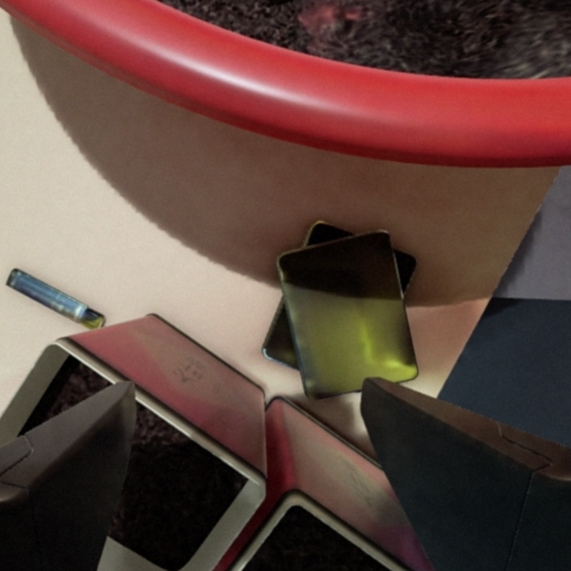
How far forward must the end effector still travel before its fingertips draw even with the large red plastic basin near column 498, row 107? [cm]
5.0

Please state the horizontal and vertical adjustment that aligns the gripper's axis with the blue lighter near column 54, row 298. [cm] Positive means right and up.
[-14.3, -4.2]

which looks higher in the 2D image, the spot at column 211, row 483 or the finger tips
the finger tips

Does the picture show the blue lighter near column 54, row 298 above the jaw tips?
yes

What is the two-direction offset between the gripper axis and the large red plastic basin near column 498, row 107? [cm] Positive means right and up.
[8.7, 7.8]

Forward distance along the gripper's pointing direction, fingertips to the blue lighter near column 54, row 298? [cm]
26.3

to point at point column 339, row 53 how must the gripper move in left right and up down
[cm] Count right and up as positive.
[9.7, 15.1]

